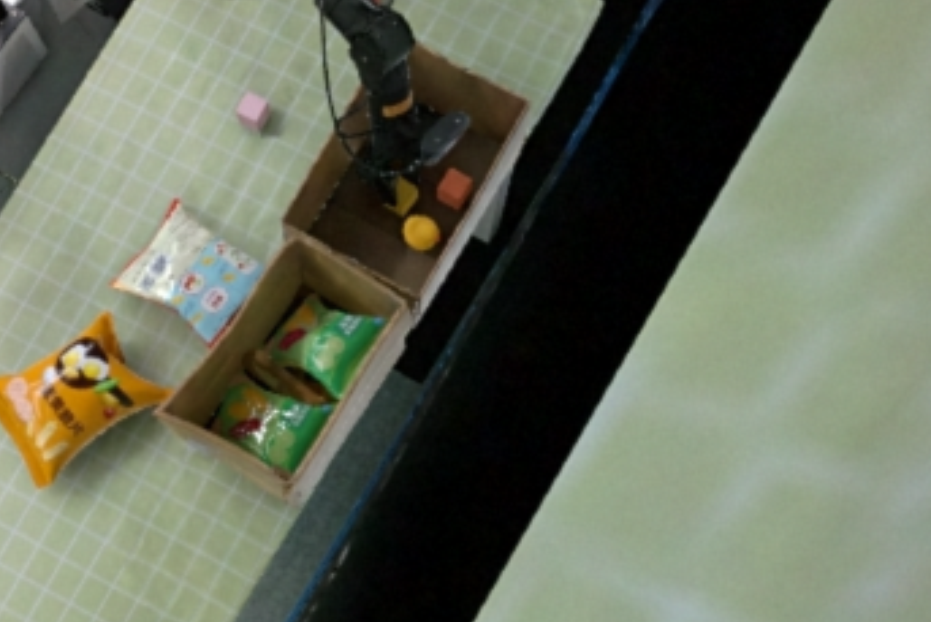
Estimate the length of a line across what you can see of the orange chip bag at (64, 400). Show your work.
Real span ≈ 18.8 cm
Endpoints: (10, 436), (124, 362)
Span in pixels = √((124 - 10)² + (436 - 362)²) = 136 px
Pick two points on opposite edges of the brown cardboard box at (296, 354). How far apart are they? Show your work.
Real span ≈ 29.3 cm
Endpoints: (224, 463), (355, 267)
Span in pixels = √((355 - 224)² + (463 - 267)²) = 236 px
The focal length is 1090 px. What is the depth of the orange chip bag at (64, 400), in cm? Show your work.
Depth = focal length · real span / span in pixels = 1090 · 18.8 / 136 = 150.7 cm
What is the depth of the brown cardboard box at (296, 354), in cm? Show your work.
Depth = focal length · real span / span in pixels = 1090 · 29.3 / 236 = 135.3 cm
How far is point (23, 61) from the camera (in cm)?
173.2
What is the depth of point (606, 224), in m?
2.283
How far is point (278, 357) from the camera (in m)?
1.444
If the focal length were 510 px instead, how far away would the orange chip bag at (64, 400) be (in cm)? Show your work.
Depth = focal length · real span / span in pixels = 510 · 18.8 / 136 = 70.5 cm
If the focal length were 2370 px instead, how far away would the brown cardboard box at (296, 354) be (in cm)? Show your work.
Depth = focal length · real span / span in pixels = 2370 · 29.3 / 236 = 294.2 cm
